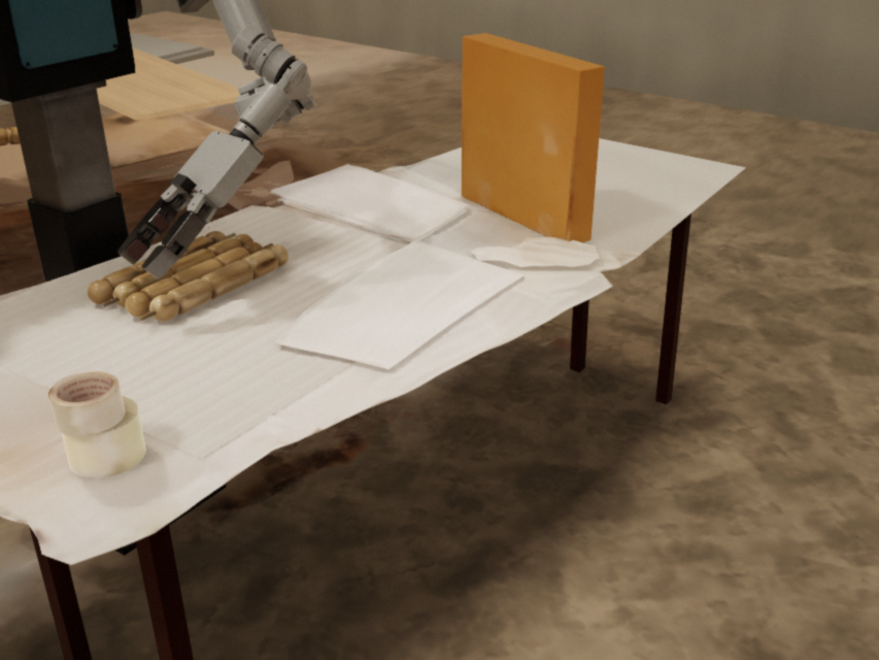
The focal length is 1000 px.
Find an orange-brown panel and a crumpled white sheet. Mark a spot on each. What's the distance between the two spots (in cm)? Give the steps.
Orange-brown panel: at (540, 118), depth ≈ 209.0 cm
Crumpled white sheet: at (564, 249), depth ≈ 208.3 cm
Difference across the image ≈ 27.8 cm
Depth difference = 209.0 − 208.3 = 0.7 cm
Distance = √(difference across the image² + depth difference²) = √(27.8² + 0.7²) = 27.8 cm
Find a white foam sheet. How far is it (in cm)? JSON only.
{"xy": [376, 329], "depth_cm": 177.8}
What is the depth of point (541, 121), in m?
2.090
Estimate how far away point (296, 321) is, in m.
1.794
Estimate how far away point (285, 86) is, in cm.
185.8
